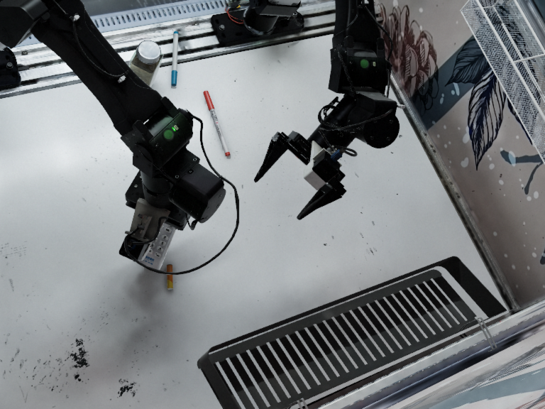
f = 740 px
From the lens, the spot at pixel 314,50 is about 160 centimetres away.
The camera sees the white wire mesh hanging basket @ 519,8 at a depth of 131 centimetres.
The camera's distance to the dark grey hanging basket @ 215,383 comes out to 86 centimetres.
In this image, the depth of the spot at pixel 524,314 is roughly 98 centimetres.
As far as I can tell, the spot at pixel 256,95 is 150 centimetres from the camera.
